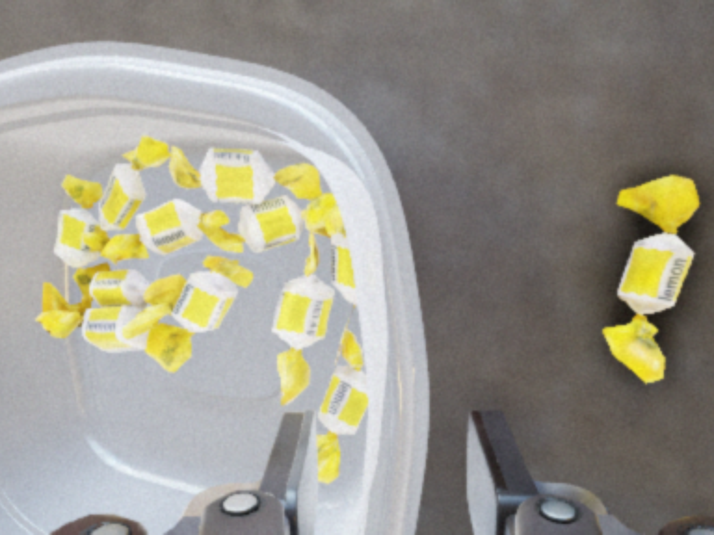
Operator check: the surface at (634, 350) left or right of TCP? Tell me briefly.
Going by the photo, right.
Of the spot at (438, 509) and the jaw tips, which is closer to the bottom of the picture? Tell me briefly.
The spot at (438, 509) is closer to the bottom edge than the jaw tips.
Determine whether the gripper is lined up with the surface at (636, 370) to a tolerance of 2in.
No.
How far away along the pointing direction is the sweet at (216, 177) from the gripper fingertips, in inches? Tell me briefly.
Approximately 3.1in.
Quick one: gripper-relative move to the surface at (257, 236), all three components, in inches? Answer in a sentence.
Shift 1.7in left, 1.5in up and 3.1in forward.
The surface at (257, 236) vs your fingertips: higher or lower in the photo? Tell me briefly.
The surface at (257, 236) is higher in the photo.
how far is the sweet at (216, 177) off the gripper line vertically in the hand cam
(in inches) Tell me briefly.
2.2in up.
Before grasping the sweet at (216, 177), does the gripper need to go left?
Yes.
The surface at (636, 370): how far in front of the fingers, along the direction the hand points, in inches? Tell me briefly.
Approximately 1.3in.
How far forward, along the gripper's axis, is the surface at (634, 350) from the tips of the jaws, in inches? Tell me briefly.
Around 1.4in forward.
